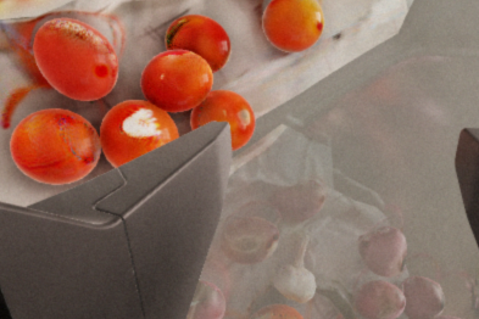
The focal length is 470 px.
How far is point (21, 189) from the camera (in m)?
0.295
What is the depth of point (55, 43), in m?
0.262
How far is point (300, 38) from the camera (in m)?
0.360
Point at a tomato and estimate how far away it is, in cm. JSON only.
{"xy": [76, 150], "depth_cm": 27.8}
